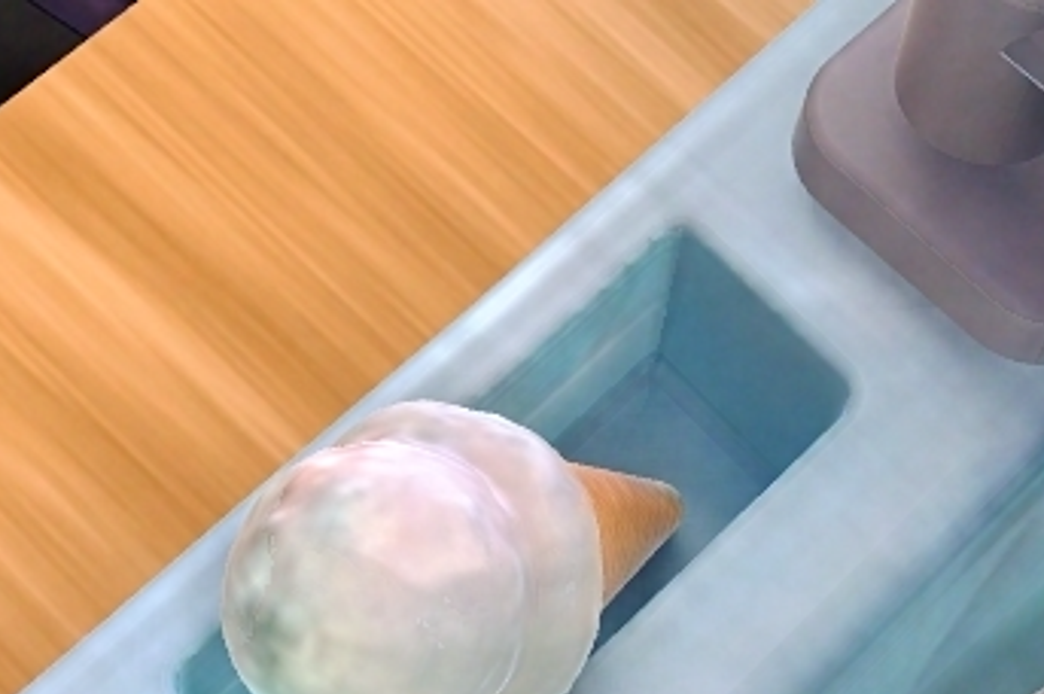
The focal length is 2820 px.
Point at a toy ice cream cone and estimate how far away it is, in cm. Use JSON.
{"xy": [369, 585], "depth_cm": 31.3}
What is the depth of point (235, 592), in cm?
32.2
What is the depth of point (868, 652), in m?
0.363
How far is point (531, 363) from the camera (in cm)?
37.4
